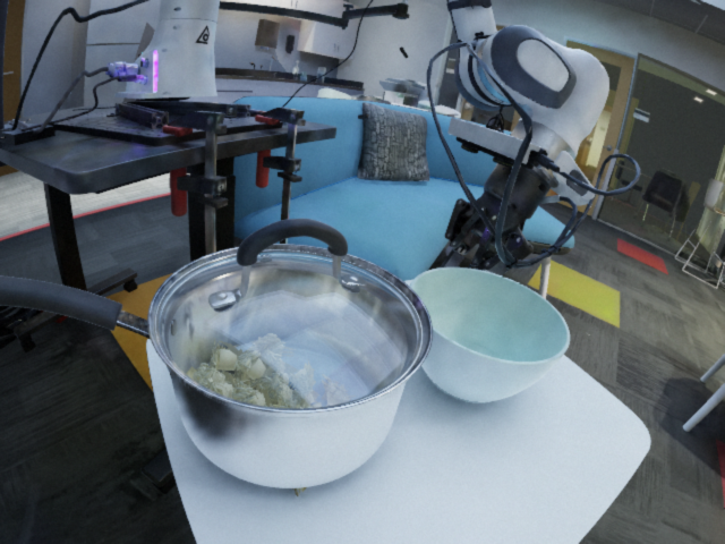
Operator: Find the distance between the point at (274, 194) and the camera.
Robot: Approx. 114.8 cm
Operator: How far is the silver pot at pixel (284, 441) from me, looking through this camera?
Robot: Approx. 17.3 cm
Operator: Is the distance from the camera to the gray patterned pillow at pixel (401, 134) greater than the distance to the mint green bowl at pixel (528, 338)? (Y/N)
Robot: Y
